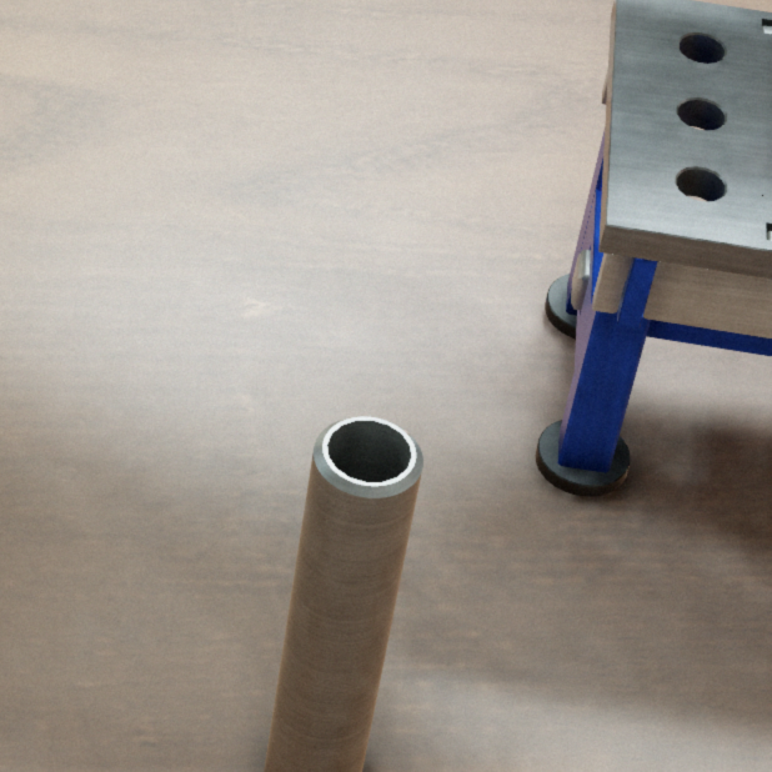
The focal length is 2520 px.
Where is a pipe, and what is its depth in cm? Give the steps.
Position in the image: (327, 581)
Edges: (292, 590), (394, 606)
Size in pixels = sqrt((394 - 292)^2 + (606 - 590)^2) = 103 px
True size ≈ 2.0 cm
Distance from the camera = focal length * true size / size in pixels = 2520 * 2.0 / 103 = 48.9 cm
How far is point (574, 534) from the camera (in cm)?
57.9
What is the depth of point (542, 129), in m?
0.685
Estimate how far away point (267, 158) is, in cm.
66.5
